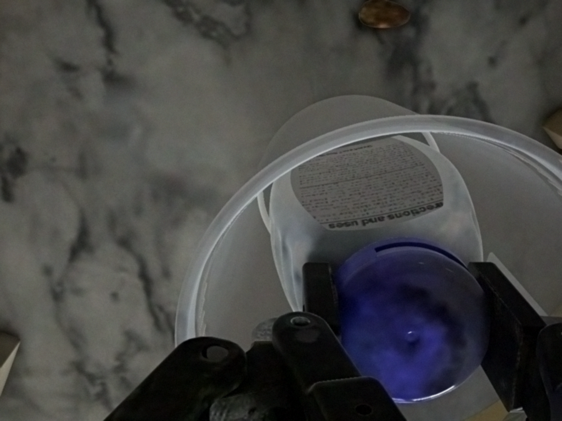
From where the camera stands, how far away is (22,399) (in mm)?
320

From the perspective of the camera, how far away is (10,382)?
12.46 inches

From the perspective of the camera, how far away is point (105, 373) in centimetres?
31.5

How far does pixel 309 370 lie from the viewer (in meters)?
0.107

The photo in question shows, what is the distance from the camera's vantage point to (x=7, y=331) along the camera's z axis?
1.006ft

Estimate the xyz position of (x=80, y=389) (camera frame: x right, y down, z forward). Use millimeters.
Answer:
(-104, 93, 318)

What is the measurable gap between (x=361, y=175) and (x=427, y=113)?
72 mm

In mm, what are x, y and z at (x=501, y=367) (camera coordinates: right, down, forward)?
(50, 36, 139)

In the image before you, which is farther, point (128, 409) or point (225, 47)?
point (225, 47)

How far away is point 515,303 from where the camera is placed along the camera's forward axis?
0.138 m

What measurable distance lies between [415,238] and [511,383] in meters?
0.041

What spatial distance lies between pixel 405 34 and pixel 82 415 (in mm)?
250

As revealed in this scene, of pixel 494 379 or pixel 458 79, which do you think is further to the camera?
pixel 458 79

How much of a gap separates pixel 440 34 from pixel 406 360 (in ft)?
0.532

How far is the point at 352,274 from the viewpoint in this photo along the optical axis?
14.6cm

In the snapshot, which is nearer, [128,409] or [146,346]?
[128,409]

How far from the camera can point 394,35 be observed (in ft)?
0.851

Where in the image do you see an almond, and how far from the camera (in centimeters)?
(369, 11), 24.9 centimeters
